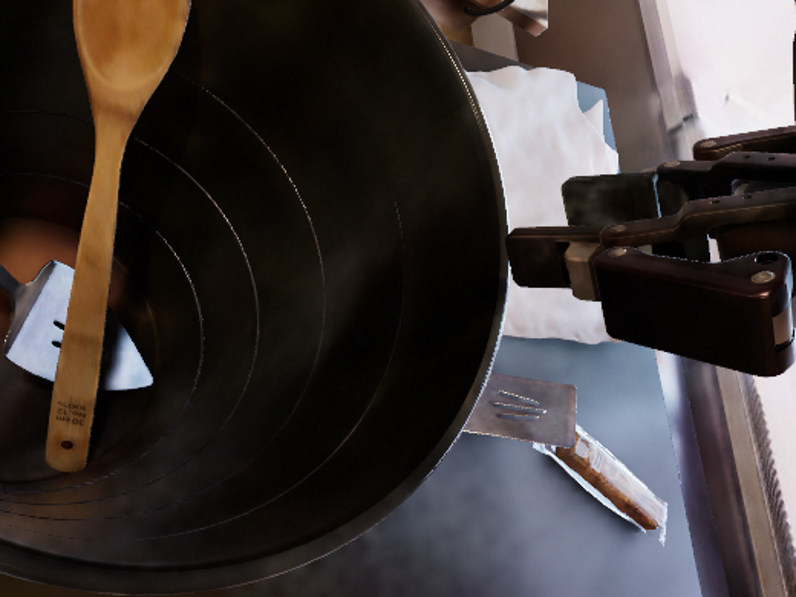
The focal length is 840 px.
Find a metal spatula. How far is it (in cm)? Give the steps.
Pixel: (556, 429)
Endpoints: (519, 440), (529, 378)
Apparent size = √((529 - 519)² + (440 - 378)²) = 63 px
Real size ≈ 5.2 cm
Depth = focal length × real size / apparent size = 840 × 5.2 / 63 = 69.3 cm
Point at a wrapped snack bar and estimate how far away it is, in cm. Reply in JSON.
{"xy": [591, 458], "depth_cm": 70.9}
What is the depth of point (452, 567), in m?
0.622
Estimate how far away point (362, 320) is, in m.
0.402
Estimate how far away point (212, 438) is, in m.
0.427
